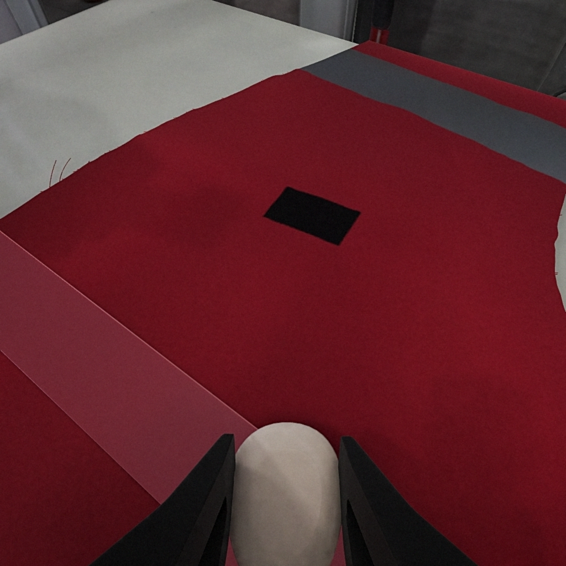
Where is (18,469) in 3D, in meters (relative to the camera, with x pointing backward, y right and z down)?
(-0.124, -0.086, 0.061)

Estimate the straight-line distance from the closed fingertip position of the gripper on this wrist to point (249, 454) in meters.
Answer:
0.011

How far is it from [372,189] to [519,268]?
0.077m

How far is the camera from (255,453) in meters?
0.106

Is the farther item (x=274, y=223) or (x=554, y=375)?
(x=274, y=223)

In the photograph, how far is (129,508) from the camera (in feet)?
0.386

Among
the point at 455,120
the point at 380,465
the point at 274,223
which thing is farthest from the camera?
the point at 455,120

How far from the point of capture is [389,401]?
0.135m

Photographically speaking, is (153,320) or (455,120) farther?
(455,120)

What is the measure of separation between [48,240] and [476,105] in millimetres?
258

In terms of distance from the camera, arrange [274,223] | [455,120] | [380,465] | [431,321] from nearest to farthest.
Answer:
[380,465] → [431,321] → [274,223] → [455,120]

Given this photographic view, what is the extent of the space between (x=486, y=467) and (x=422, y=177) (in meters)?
0.141

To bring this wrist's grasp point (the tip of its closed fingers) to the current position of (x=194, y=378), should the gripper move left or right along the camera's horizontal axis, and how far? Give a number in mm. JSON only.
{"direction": "left", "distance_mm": 34}

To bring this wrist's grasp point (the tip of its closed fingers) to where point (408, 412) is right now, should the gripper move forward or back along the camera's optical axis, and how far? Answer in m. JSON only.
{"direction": "forward", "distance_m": 0.029}

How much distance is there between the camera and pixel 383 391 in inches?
5.41

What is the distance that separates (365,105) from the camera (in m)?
0.243

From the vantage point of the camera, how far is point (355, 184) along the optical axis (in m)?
0.201

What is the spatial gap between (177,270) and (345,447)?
4.28 inches

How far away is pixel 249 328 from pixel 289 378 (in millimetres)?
26

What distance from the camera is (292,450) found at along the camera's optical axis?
106mm

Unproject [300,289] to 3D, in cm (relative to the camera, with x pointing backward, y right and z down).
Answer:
(-16.3, 0.8, 0.3)

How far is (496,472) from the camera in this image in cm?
12.2

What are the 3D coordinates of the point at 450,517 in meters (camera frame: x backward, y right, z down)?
(-0.115, 0.051, 0.071)

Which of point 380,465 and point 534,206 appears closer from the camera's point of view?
point 380,465

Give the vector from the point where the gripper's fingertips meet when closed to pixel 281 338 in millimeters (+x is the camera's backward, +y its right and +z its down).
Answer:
(-46, -2, -25)

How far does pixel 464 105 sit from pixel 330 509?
0.805ft

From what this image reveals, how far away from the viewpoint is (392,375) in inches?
5.55
